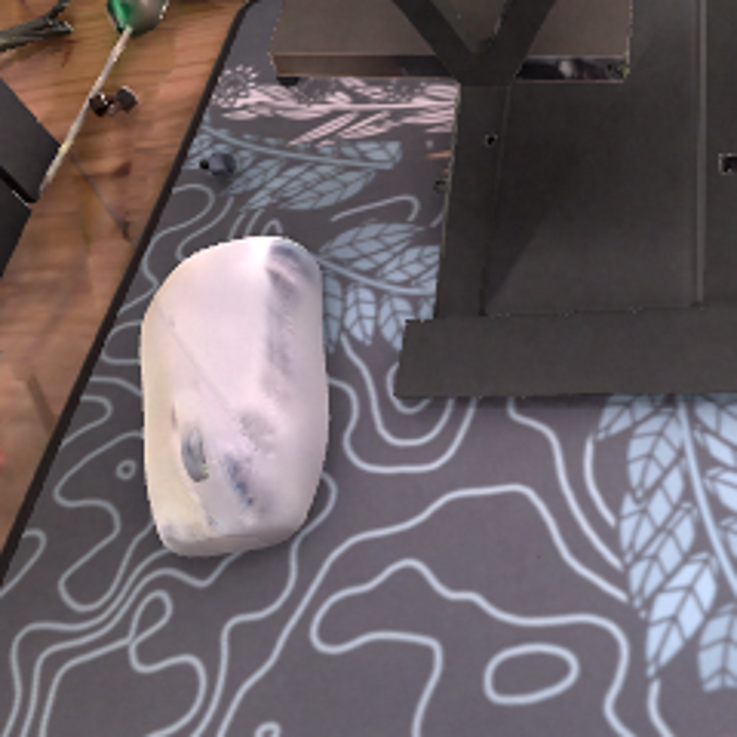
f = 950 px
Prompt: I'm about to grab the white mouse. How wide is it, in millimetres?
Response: 57 mm.

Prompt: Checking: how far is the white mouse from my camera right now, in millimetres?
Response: 291 mm.

